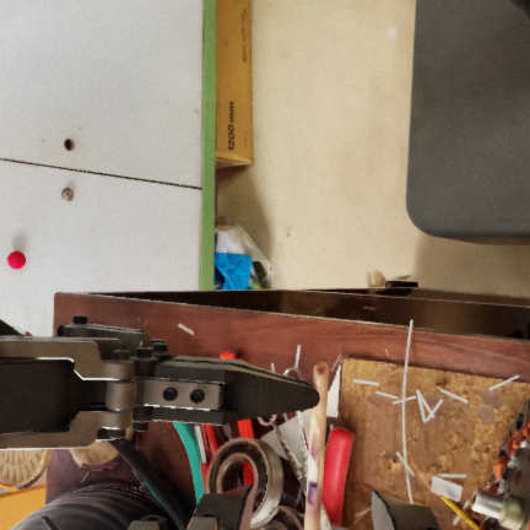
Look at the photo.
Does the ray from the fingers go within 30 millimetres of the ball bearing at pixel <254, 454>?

Nope

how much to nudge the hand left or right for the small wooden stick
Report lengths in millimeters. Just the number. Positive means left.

-3

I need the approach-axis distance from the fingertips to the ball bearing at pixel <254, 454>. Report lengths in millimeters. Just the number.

273

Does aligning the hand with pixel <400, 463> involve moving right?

Yep

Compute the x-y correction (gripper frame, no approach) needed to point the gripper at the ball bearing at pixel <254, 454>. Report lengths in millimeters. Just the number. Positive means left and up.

[40, -58]

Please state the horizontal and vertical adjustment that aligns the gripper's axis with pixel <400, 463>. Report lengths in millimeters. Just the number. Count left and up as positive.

[-62, -51]

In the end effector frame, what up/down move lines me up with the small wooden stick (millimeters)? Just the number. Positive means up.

39

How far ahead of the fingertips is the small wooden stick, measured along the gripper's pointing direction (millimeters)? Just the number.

21

